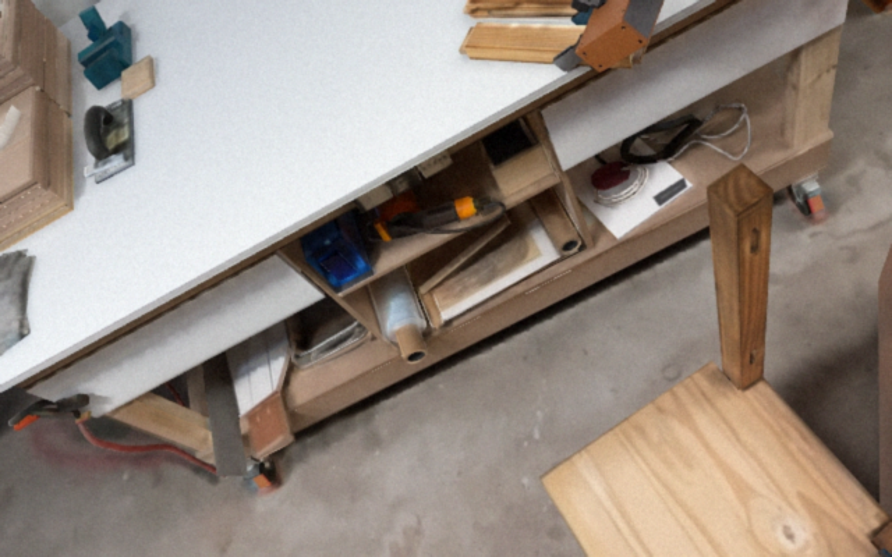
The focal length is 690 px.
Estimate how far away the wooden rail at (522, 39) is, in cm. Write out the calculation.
True size ≈ 5.8 cm
Endpoints: (521, 62), (523, 23)
Size in pixels = √((523 - 521)² + (62 - 23)²) = 39 px
Depth = focal length · true size / size in pixels = 690 · 5.8 / 39 = 102.6 cm
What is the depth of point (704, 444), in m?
1.053
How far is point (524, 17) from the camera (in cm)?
104.1
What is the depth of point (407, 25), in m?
1.143
